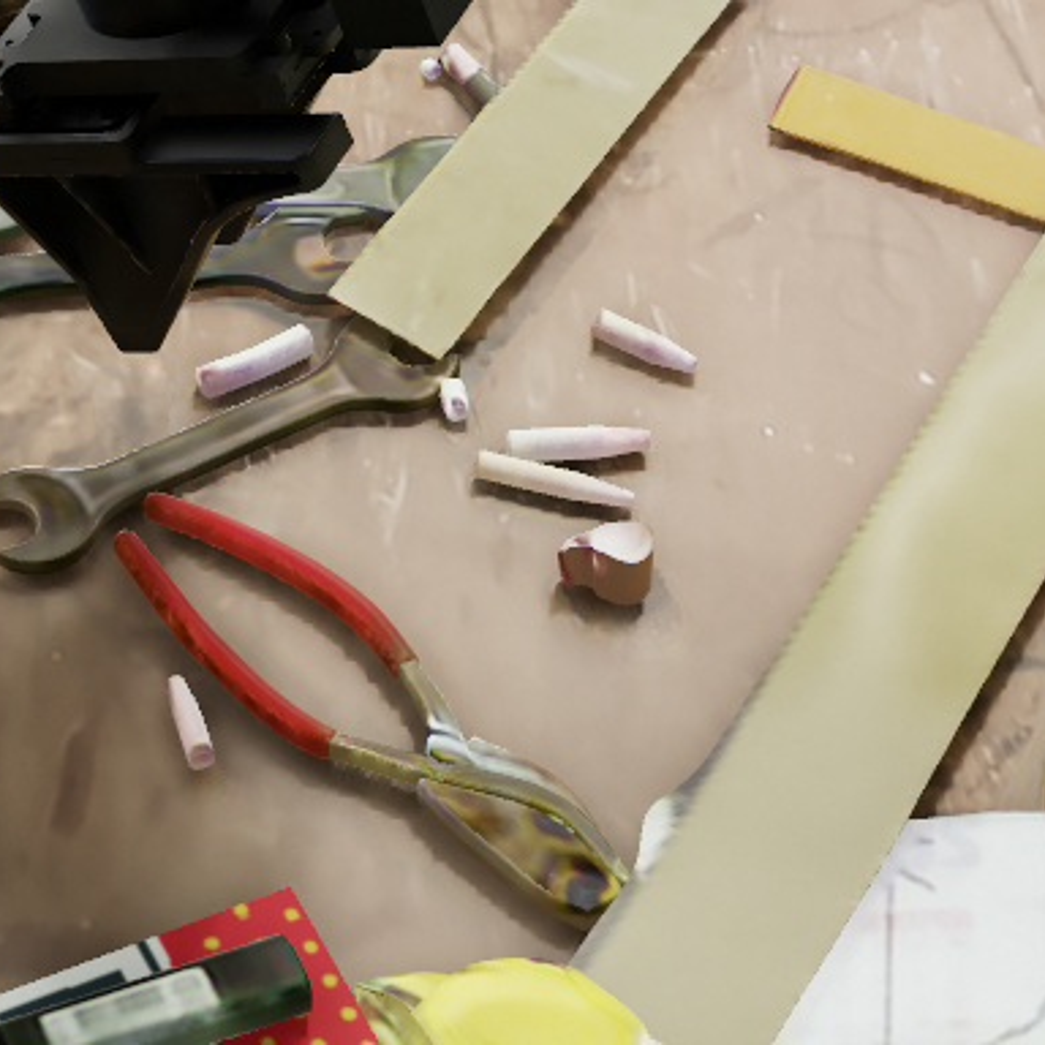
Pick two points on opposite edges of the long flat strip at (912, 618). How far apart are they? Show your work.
Actual size ≈ 5.3 cm
Edge pixels: (831, 568), (992, 667)
Size in the image = √((992 − 831)² + (667 − 568)²) = 189 px
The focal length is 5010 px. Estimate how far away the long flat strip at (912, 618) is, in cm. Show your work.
Distance = focal length × actual size / size in the image = 5010 × 5.3 / 189 = 140.5 cm
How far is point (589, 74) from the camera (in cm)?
147.2
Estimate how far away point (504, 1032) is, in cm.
123.6
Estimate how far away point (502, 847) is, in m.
1.286
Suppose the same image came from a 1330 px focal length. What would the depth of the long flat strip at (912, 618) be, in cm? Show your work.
Distance = focal length × actual size / size in the image = 1330 × 5.3 / 189 = 37.3 cm
